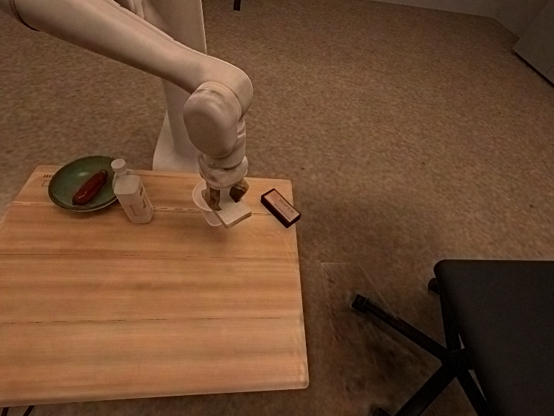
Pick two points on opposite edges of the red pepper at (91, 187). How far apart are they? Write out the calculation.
Physical span ≈ 13.4 cm
Edges: (77, 204), (107, 170)
Apparent span = √((107 - 77)² + (204 - 170)²) = 45 px
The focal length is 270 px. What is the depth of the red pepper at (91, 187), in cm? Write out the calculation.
Distance = focal length × physical span / apparent span = 270 × 13.4 / 45 = 80.4 cm
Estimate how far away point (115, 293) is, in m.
0.650
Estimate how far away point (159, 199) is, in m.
0.823
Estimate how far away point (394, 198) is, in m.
1.573
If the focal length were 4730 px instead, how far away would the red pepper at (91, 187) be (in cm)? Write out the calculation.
Distance = focal length × physical span / apparent span = 4730 × 13.4 / 45 = 1408.5 cm
